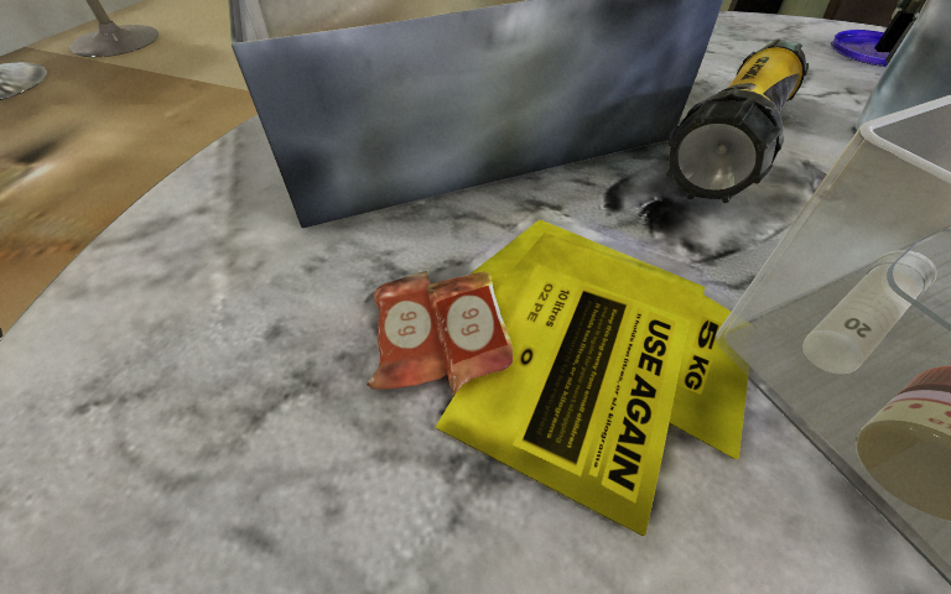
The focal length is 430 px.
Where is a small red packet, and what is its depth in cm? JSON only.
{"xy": [471, 344], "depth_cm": 22.4}
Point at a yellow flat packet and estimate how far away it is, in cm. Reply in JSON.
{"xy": [602, 434], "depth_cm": 20.0}
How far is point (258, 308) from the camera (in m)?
0.252
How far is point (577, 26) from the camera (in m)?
0.258
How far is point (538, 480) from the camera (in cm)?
18.7
